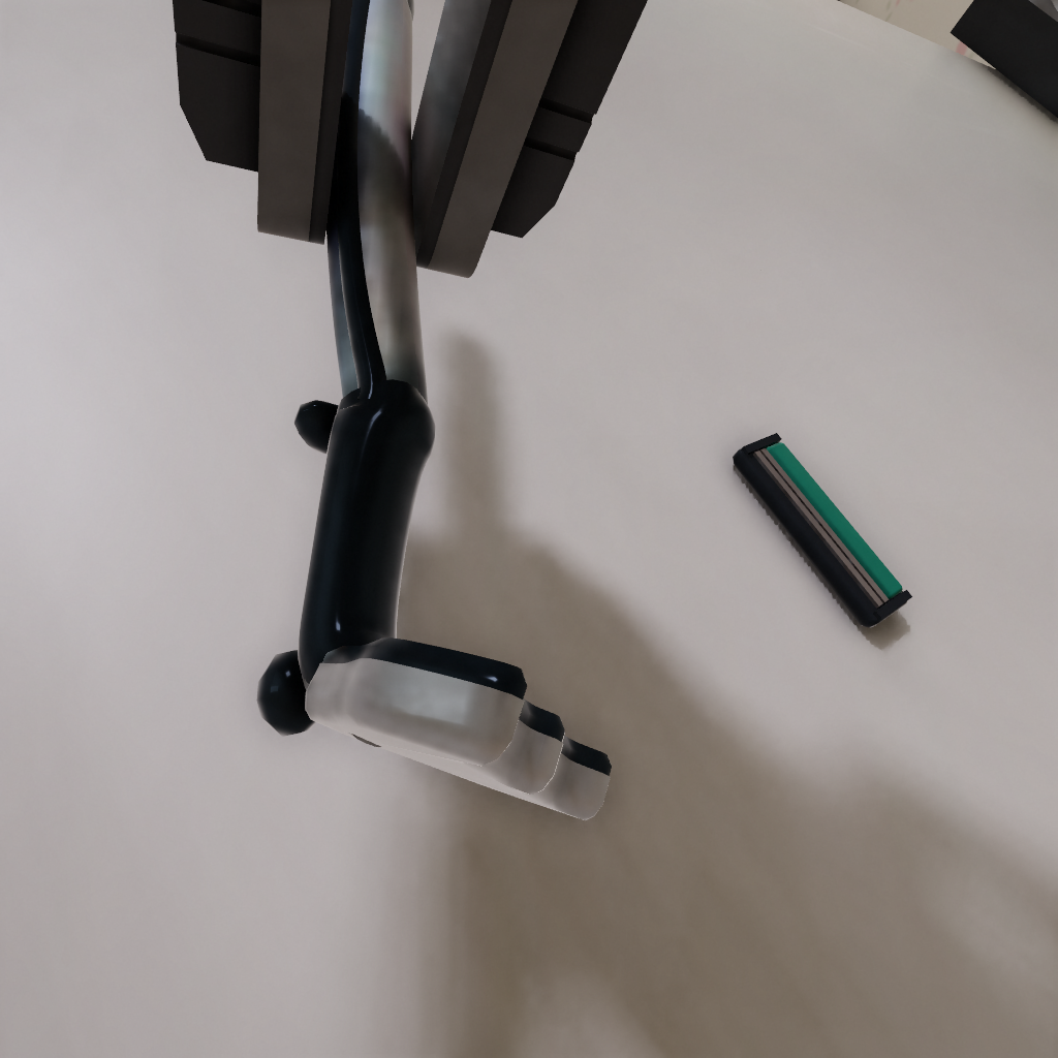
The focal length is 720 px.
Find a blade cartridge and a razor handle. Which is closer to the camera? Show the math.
Blade cartridge: pixel (862, 568), depth ≈ 12.6 cm
Razor handle: pixel (526, 748), depth ≈ 4.4 cm
Compare the depths: 4.4 < 12.6
Closer: razor handle
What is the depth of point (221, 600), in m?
0.091
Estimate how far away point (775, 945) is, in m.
0.091
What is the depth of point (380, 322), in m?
0.065
